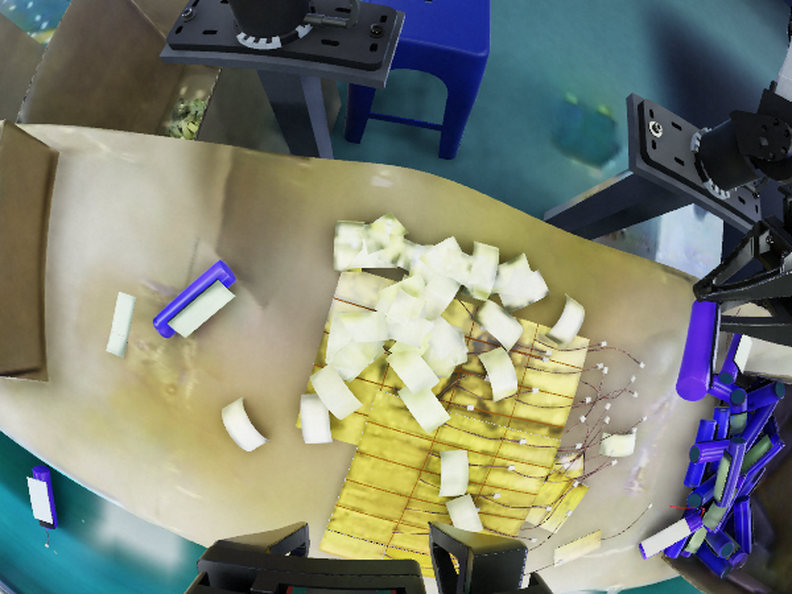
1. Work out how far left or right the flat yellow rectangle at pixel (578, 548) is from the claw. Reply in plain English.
The left/right displacement of the flat yellow rectangle at pixel (578, 548) relative to the tool tip is 18.3 cm right.
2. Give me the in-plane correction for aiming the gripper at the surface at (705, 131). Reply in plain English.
For a straight-on approach to the surface at (705, 131), shift the end effector 33.8 cm right and 28.6 cm up.
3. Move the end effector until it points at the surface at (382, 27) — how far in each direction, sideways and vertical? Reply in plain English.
To aim the arm at the surface at (382, 27), jog it 1.0 cm right and 33.8 cm up.
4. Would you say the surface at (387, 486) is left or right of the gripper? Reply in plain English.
With respect to the fingers, the surface at (387, 486) is located on the right.
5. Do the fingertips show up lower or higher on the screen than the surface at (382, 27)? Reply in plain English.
The fingertips are lower in the 2D image.
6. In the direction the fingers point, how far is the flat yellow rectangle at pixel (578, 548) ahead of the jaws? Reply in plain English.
Along the tool axis, the flat yellow rectangle at pixel (578, 548) sits beyond the tool tip by 9.1 cm.
